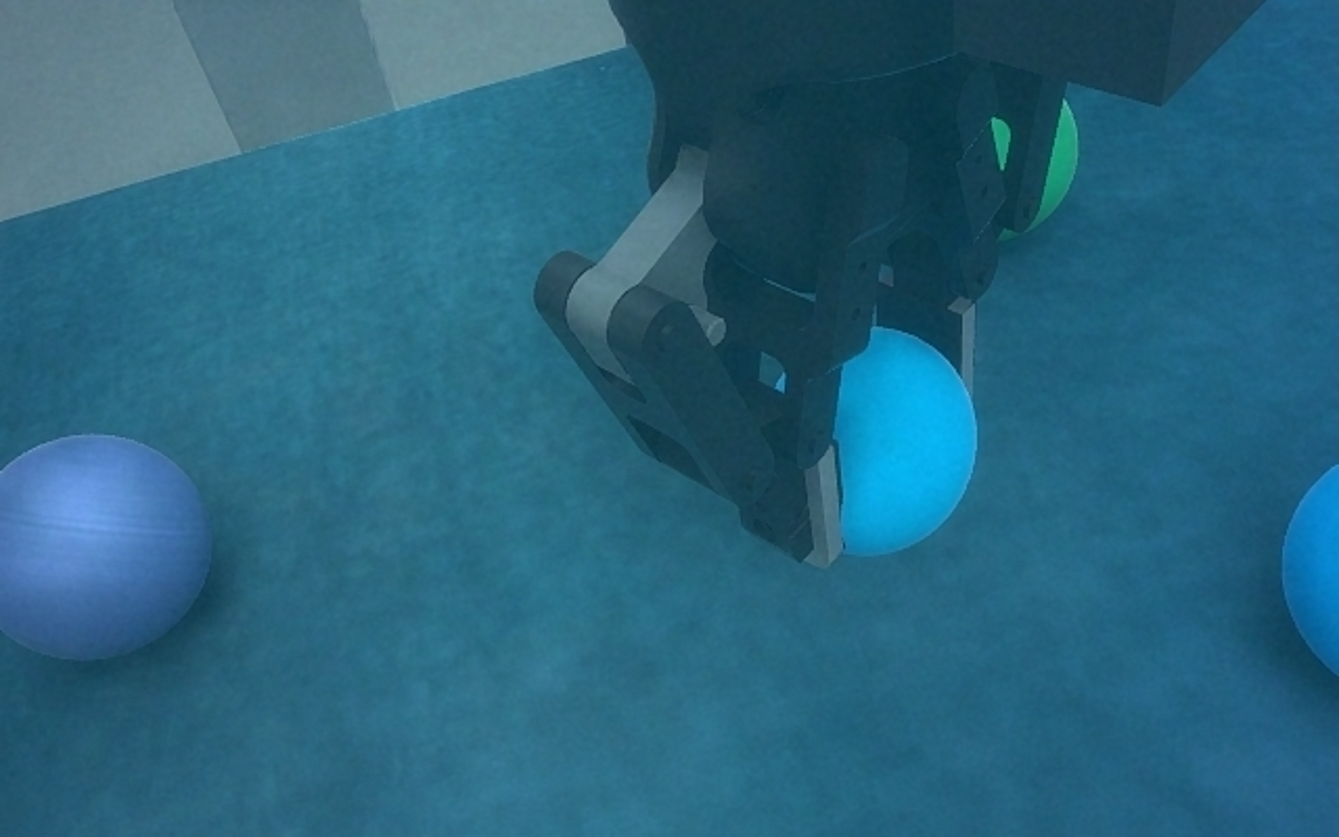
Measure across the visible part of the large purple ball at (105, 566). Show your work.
Physical size ≈ 6.2 cm
Edge pixels: (105, 435), (105, 659)
Size in the image = 659 − 435 = 224 px
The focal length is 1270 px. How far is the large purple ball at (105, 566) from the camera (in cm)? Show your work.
Depth = focal length × physical size ÷ size in the image = 1270 × 6.2 ÷ 224 = 35.2 cm
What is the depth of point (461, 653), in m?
0.357
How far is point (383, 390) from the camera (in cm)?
43.8
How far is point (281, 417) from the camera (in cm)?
43.6
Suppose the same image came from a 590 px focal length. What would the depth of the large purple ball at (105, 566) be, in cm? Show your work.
Depth = focal length × physical size ÷ size in the image = 590 × 6.2 ÷ 224 = 16.3 cm
